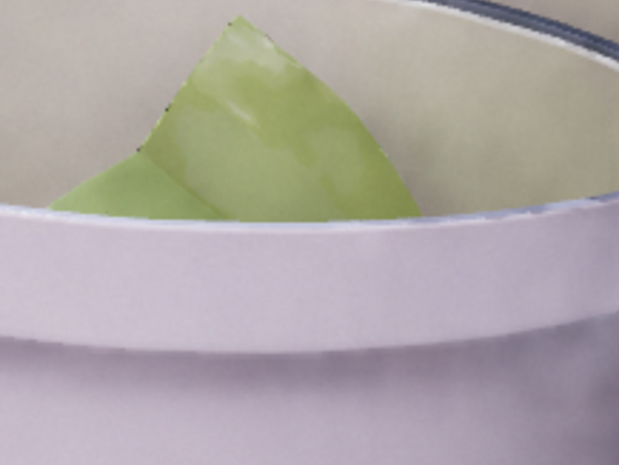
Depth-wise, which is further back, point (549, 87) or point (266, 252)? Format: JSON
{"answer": "point (549, 87)"}

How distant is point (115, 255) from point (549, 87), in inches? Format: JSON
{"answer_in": 4.0}

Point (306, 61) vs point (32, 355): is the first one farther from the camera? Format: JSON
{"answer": true}

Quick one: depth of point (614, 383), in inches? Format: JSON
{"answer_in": 8.5}

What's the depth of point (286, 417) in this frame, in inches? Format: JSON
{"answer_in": 7.8}

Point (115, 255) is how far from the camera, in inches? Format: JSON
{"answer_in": 7.4}

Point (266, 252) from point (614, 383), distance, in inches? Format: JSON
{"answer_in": 1.5}

